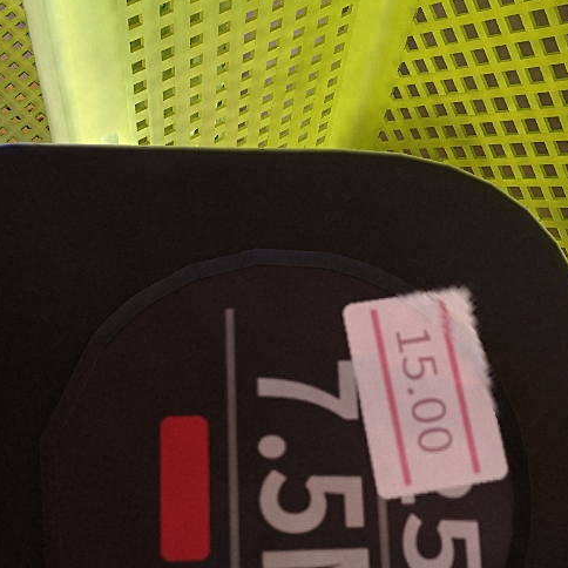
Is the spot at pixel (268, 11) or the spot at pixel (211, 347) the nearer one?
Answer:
spot at pixel (211, 347)
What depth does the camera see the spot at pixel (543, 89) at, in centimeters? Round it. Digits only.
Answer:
31
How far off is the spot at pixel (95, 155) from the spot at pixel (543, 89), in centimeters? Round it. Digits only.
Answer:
24
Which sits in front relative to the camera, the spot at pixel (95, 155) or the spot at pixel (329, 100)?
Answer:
spot at pixel (95, 155)
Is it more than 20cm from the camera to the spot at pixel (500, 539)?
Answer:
no
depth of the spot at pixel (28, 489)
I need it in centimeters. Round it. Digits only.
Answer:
9
